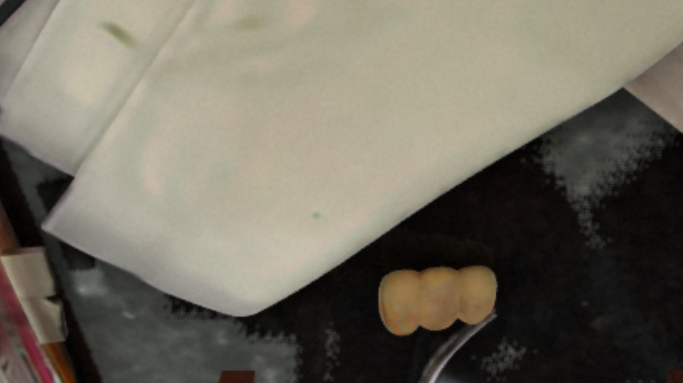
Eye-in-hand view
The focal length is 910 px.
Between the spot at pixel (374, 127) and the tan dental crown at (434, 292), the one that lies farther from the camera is the tan dental crown at (434, 292).
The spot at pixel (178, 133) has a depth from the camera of 128 mm.
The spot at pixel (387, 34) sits 113 mm from the camera.
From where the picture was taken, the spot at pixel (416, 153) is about 125 mm away.
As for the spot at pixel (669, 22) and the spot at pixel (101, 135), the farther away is the spot at pixel (101, 135).
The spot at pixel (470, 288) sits 147 mm from the camera.
